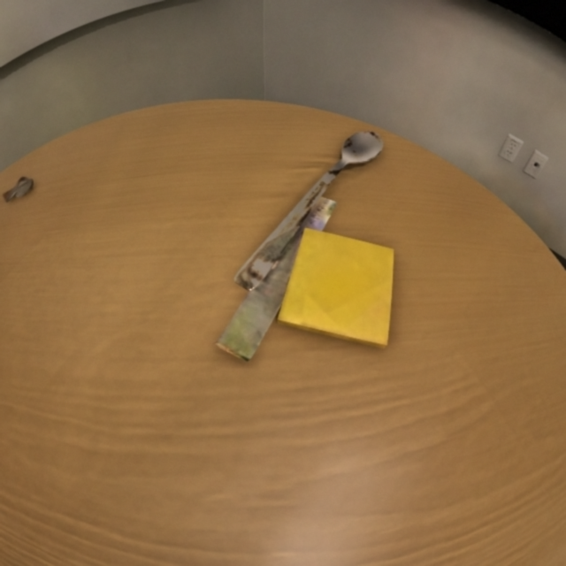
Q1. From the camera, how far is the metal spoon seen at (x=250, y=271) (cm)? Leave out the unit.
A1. 17.5

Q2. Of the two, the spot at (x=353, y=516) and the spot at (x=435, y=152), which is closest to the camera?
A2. spot at (x=353, y=516)

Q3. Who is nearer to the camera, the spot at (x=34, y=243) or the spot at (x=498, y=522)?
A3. spot at (x=498, y=522)

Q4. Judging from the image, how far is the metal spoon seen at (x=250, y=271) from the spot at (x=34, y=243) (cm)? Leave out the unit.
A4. 20.1

